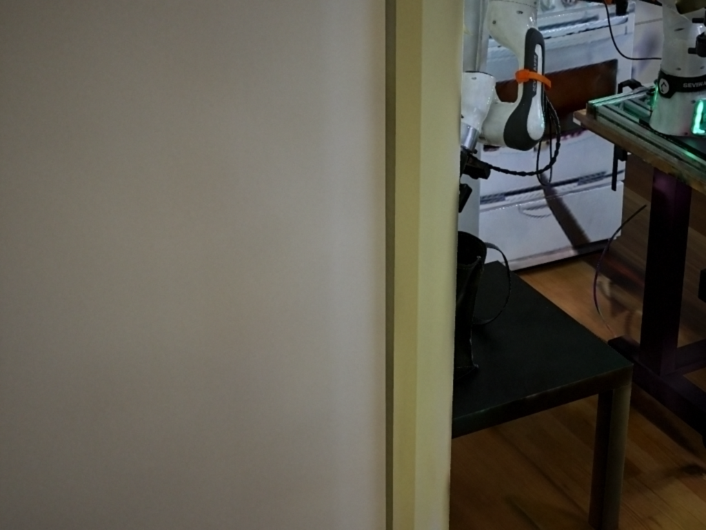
Point x=120, y=226 is less than 6 m from camera, true? True or false?
true

From the camera, how far is point x=584, y=250, in metres? Use a full sentence.
From the lens, point x=584, y=250 is about 4.5 m away.

At what distance from the camera does point x=558, y=36 appear, in metres? Use a full sentence.
Looking through the camera, point x=558, y=36 is about 4.0 m away.

